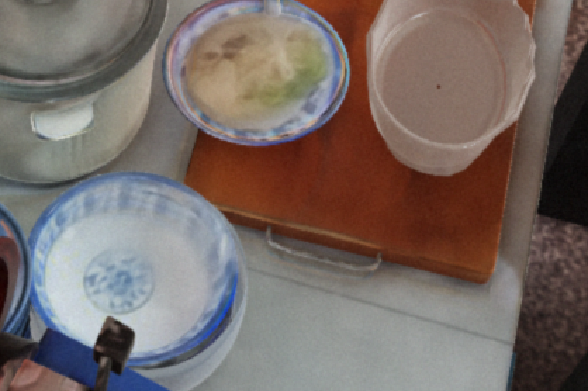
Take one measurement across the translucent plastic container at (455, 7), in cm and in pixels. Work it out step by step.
True size ≈ 16.0 cm
Edge pixels: (367, 73), (534, 66)
Apparent size = sqrt((534 - 367)^2 + (73 - 66)^2) = 167 px
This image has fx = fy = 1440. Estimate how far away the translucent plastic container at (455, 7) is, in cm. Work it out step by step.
Distance from the camera = focal length * true size / apparent size = 1440 * 16.0 / 167 = 138.0 cm
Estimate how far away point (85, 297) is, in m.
1.236
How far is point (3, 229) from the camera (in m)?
1.241
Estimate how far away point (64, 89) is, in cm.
122.9
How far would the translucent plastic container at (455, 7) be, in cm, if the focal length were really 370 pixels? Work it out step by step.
Distance from the camera = focal length * true size / apparent size = 370 * 16.0 / 167 = 35.4 cm
